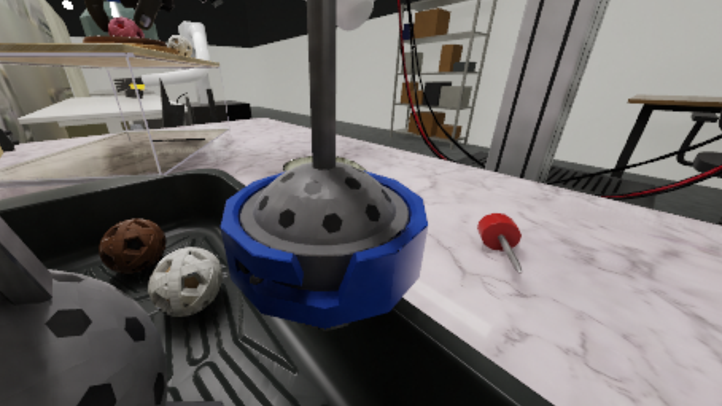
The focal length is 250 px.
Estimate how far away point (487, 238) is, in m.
0.23
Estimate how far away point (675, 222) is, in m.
0.27
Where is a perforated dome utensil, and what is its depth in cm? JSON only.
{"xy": [349, 220], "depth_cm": 6.2}
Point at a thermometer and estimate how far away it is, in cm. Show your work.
Pixel: (498, 231)
Edges: (497, 250), (517, 226)
Apparent span = sqrt((517 - 497)**2 + (250 - 226)**2) = 31 px
Actual span ~ 2.7 cm
Distance = focal length * actual span / apparent span = 250 * 2.7 / 31 = 21.8 cm
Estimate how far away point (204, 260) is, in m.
0.16
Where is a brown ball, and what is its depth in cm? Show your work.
Pixel: (142, 249)
Edges: (120, 222), (144, 270)
Apparent span = sqrt((144 - 120)**2 + (270 - 222)**2) = 54 px
Actual span ~ 4.1 cm
Distance = focal length * actual span / apparent span = 250 * 4.1 / 54 = 19.0 cm
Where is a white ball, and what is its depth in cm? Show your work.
Pixel: (190, 293)
Edges: (162, 258), (208, 304)
Apparent span = sqrt((208 - 162)**2 + (304 - 258)**2) = 65 px
Actual span ~ 4.1 cm
Distance = focal length * actual span / apparent span = 250 * 4.1 / 65 = 15.8 cm
